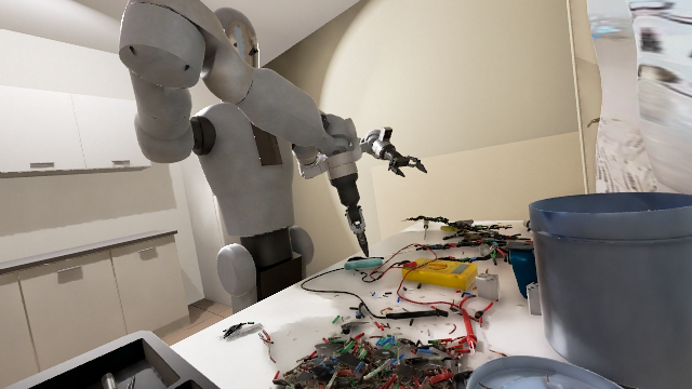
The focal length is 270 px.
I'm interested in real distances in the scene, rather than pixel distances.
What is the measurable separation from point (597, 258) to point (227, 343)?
0.49m

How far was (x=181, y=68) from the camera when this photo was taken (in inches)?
13.48

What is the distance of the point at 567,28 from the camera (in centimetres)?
154.7

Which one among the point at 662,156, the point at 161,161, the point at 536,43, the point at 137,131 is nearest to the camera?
the point at 662,156

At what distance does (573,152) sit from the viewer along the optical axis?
5.259 ft

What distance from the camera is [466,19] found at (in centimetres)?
186.0

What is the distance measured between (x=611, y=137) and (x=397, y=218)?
2.05m

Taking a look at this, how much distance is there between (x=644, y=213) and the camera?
8.80 inches

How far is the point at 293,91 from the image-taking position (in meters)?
0.51

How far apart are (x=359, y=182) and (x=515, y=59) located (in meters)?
1.51

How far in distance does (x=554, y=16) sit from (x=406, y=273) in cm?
193.1

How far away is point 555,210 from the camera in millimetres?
349

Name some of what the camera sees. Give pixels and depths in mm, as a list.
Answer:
- teal handle (358,264): 654 mm
- yellow multimeter (449,271): 508 mm

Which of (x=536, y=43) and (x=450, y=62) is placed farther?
(x=450, y=62)

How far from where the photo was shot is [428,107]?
210.8 cm

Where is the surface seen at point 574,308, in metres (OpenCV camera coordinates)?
(0.227, 0.113, 0.267)

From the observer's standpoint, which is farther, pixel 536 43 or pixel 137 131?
pixel 536 43

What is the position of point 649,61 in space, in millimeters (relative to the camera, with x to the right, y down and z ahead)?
(324, -143, 288)
